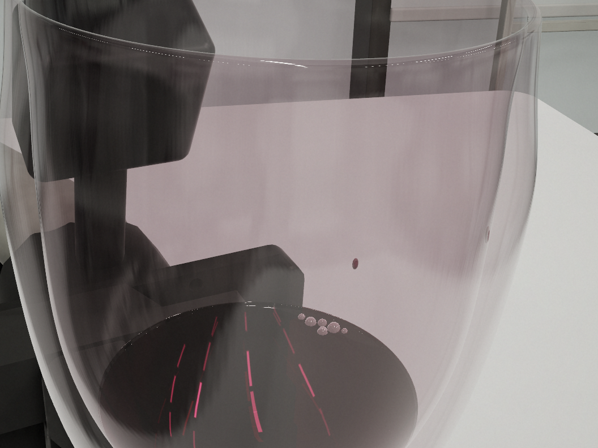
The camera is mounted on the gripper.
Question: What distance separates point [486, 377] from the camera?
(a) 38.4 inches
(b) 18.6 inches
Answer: (b)

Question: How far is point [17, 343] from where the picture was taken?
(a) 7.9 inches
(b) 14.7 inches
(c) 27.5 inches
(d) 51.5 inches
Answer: (a)

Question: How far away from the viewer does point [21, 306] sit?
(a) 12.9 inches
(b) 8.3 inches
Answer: (b)

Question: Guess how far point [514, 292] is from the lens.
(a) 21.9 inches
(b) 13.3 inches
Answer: (a)

